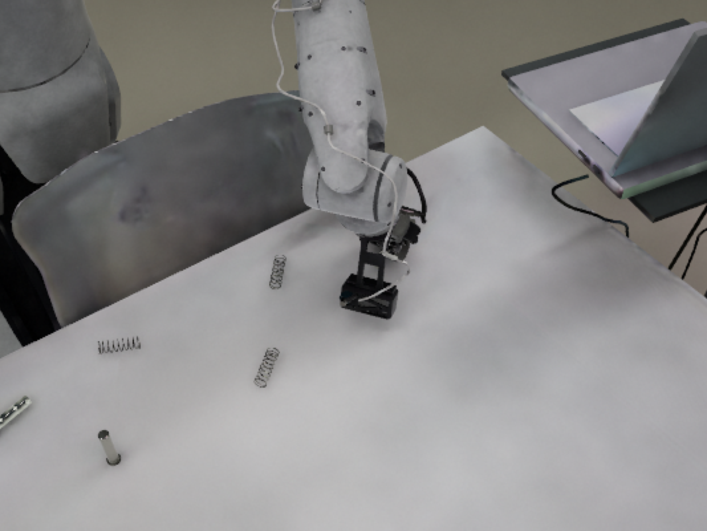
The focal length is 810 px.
Can you tell me whether the spot at pixel x=332, y=175 or the spot at pixel x=516, y=351 is closer to the camera?
a: the spot at pixel x=332, y=175
b: the spot at pixel x=516, y=351
a
The laptop located at x=651, y=133 closer than 50 centimetres to the lens?
a: No
b: Yes
a
I'd like the distance from the camera to the silver metal pin located at x=13, y=412.
a: 93 centimetres
b: 133 centimetres
a
From the camera, how far is the spot at pixel x=175, y=499?
a: 88 centimetres
b: 23 centimetres
c: 36 centimetres
d: 56 centimetres
a
Is distance camera to the spot at pixel x=520, y=141 smaller than 600 centimetres?
a: No
b: Yes
b
Let me know the depth of the spot at pixel x=141, y=356.
a: 273 centimetres
b: 100 centimetres
c: 451 centimetres
d: 165 centimetres
b
